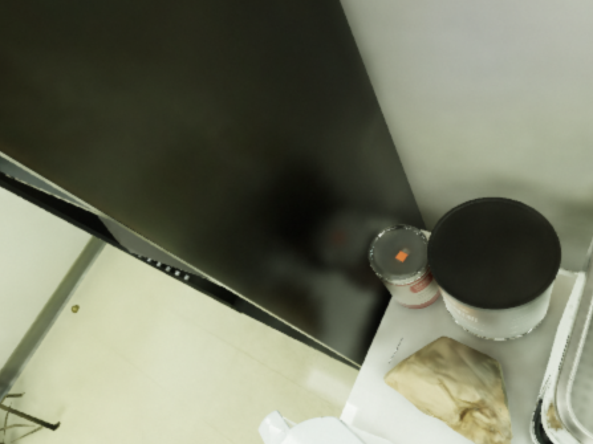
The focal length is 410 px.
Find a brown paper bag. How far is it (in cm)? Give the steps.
Pixel: (476, 415)
Edge pixels: (442, 421), (485, 353)
Span in pixels = √((485 - 442)² + (421 - 353)²) = 80 px
Actual span ≈ 11.3 cm
Depth = focal length · actual span / span in pixels = 410 · 11.3 / 80 = 57.9 cm
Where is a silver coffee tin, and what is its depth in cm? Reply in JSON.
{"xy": [426, 285], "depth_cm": 62.4}
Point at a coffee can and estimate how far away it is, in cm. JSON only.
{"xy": [511, 328], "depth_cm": 56.9}
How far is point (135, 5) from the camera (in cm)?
25.5
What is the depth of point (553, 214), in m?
0.613
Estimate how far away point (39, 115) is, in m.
0.227
